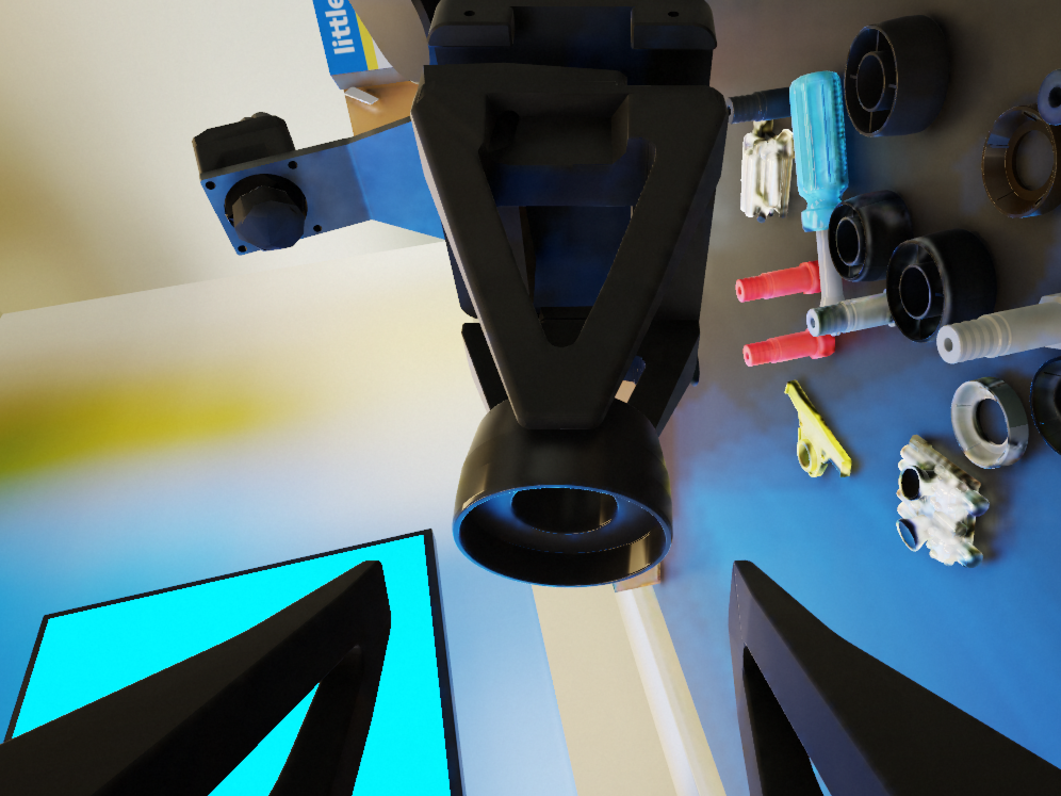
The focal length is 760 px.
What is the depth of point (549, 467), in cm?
13.3
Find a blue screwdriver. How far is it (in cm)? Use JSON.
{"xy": [823, 102], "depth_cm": 38.2}
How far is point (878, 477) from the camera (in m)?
0.440
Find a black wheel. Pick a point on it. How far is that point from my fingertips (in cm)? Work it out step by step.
Where the fingertips would meet: at (558, 590), depth ≈ 13.2 cm
Black wheel: at (502, 503), depth ≈ 15.1 cm
Ahead = object depth − fingertip depth = 15.1 − 13.2 = 1.9 cm
Right of the fingertips ≈ -1.3 cm
Down from the fingertips ≈ -1.3 cm
Straight-line distance = √(ahead² + right² + down²) = √(1.9² + (-1.3)² + (-1.3)²) = 2.6 cm
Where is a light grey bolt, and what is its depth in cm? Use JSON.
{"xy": [835, 318], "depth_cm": 35.5}
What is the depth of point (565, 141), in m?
0.163
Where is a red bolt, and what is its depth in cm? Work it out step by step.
Position in the image: (822, 345)
Edges: (743, 351), (834, 340)
Size in pixels = √((834 − 743)² + (351 − 340)²) = 92 px
Real size ≈ 5.5 cm
Depth = focal length × real size ÷ size in pixels = 760 × 5.5 ÷ 92 = 45.4 cm
